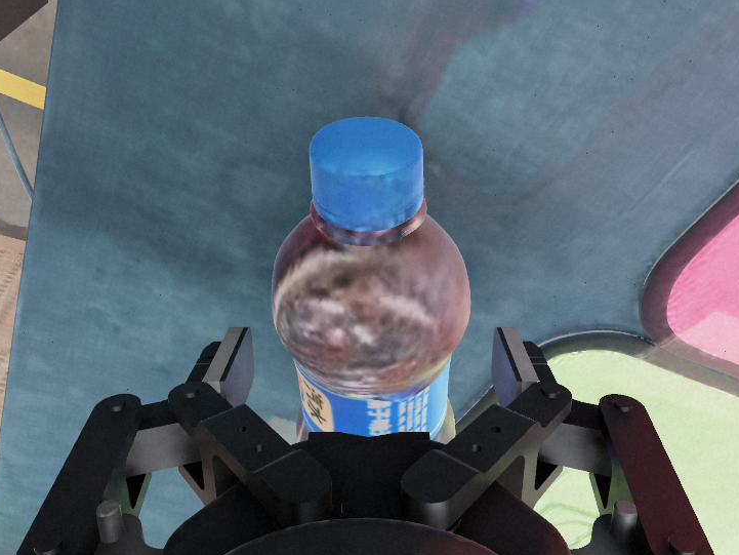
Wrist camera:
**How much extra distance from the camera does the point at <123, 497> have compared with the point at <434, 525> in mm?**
26 mm.

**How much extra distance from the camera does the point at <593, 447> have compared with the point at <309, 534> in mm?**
72 mm.

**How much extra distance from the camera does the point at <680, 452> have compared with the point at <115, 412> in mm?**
134 mm.

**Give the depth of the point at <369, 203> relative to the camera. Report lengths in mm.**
148 mm.

